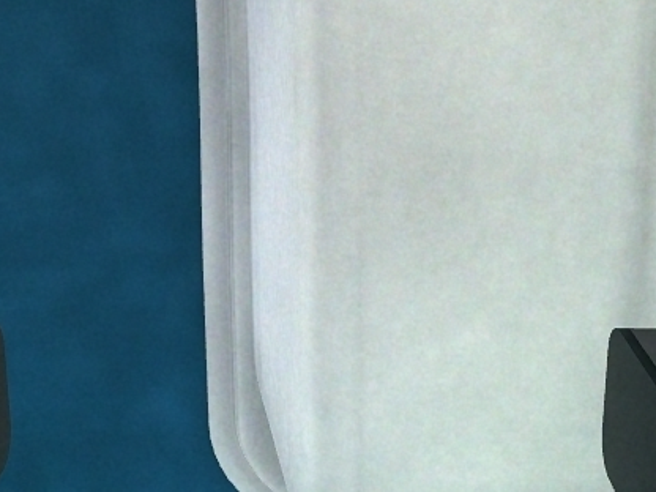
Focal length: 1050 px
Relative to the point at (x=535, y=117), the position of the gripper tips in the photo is lower.
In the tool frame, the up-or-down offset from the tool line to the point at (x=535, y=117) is 0.028 m up.
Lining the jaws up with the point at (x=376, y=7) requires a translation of 0.011 m right and 0.049 m up.
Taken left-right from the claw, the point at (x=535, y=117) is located 0.041 m right.
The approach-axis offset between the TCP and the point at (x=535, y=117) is 0.050 m.
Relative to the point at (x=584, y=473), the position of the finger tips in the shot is higher.
